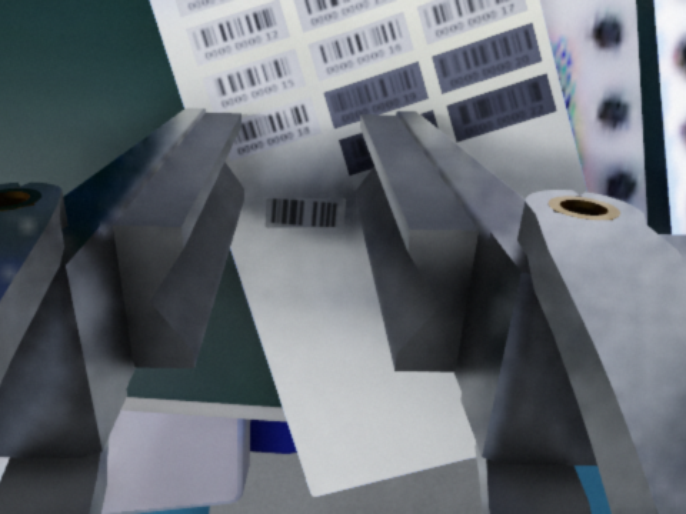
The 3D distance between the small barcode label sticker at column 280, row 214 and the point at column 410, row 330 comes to 6.3 cm.
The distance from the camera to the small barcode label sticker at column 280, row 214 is 12.3 cm.
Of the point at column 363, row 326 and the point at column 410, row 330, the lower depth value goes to the point at column 410, row 330.
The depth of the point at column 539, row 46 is 12.2 cm.
